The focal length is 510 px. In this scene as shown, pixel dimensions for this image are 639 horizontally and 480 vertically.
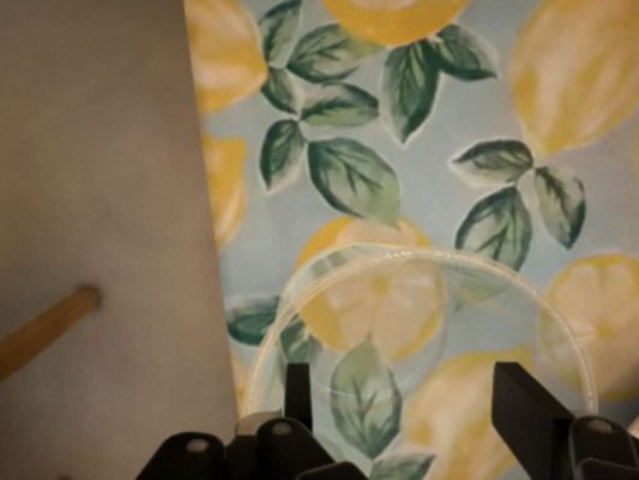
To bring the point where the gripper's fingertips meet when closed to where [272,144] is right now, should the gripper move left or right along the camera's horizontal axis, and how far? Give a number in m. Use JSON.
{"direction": "left", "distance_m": 0.048}

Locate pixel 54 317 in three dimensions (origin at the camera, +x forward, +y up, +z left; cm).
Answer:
(82.6, -12.8, 43.8)

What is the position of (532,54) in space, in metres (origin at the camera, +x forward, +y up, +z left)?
(0.243, 0.087, -0.100)

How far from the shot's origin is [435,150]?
9.75 inches

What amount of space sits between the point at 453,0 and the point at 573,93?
0.235 ft

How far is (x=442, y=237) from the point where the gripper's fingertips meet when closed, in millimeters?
105

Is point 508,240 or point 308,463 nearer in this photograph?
point 308,463

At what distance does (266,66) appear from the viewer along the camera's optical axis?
0.784ft

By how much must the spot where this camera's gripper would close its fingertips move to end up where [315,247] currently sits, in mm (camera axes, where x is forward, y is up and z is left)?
(84, 44, 28)

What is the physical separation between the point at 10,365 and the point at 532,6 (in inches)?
29.29

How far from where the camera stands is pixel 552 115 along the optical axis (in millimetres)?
248

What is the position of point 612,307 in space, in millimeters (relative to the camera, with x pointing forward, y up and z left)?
(262, -34, -146)

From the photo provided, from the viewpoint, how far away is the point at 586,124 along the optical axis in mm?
249

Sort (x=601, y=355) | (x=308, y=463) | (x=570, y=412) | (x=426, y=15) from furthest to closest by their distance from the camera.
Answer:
(x=601, y=355) > (x=426, y=15) > (x=570, y=412) > (x=308, y=463)

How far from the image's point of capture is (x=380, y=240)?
9.95 inches

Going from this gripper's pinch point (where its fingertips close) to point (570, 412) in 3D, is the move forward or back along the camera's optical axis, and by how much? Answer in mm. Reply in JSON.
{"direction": "back", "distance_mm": 37}

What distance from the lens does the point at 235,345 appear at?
25.9 centimetres

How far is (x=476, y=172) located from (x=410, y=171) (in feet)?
0.105

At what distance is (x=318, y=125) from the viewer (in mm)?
243

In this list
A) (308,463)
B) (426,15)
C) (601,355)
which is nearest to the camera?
(308,463)

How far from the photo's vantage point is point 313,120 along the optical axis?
0.797 ft

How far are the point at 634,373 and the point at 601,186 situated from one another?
0.321 ft

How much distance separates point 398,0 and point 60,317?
0.793m

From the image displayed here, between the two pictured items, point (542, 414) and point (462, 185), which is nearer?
point (542, 414)

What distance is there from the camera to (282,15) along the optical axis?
0.773 ft

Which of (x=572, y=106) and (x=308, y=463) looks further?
(x=572, y=106)
